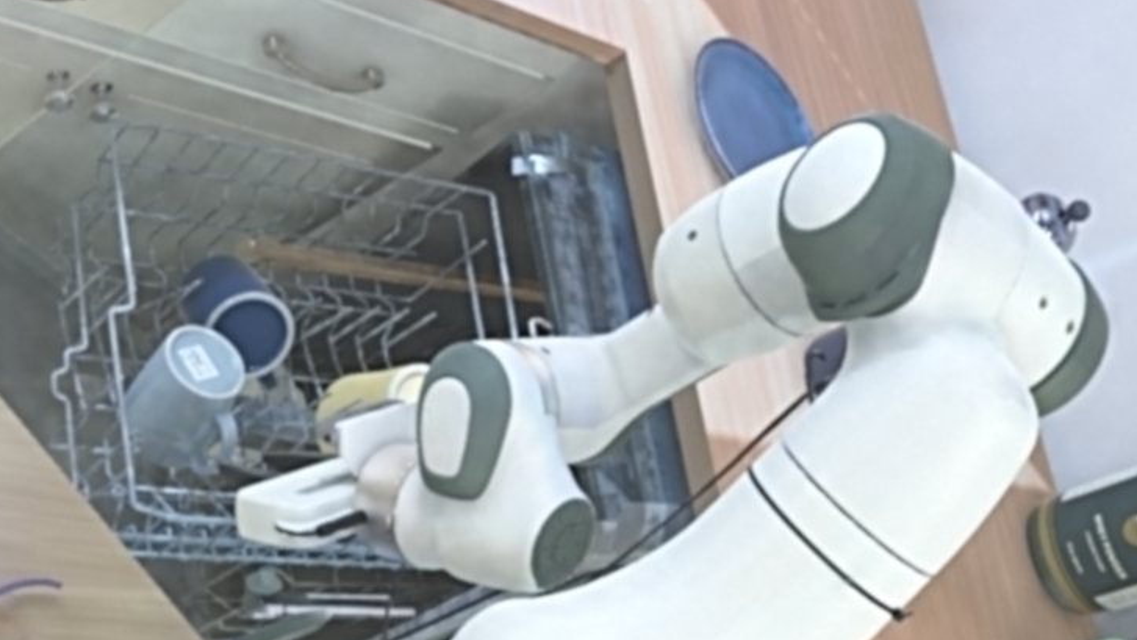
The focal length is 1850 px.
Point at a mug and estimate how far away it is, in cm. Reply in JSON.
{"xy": [172, 432], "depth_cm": 156.1}
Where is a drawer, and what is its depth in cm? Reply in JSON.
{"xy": [393, 66], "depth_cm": 178.0}
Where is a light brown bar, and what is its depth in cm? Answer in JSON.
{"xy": [244, 249], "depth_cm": 177.4}
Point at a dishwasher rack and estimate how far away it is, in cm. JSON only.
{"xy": [254, 412], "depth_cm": 174.8}
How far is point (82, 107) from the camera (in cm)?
175.0
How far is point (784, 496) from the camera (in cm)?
98.1
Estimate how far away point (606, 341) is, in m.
1.38
